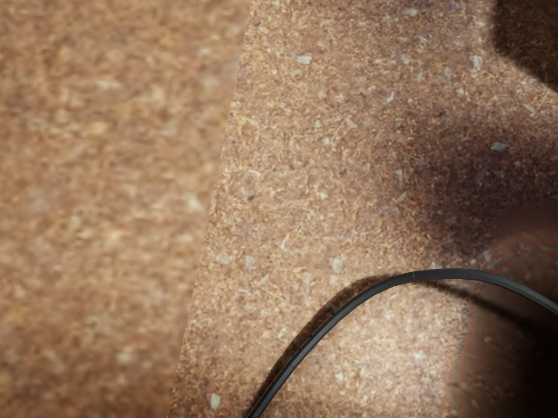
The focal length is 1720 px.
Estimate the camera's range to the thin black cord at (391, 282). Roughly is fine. 1.15 metres
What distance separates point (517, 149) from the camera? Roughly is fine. 1.21 metres
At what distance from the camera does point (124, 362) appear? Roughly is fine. 1.17 metres
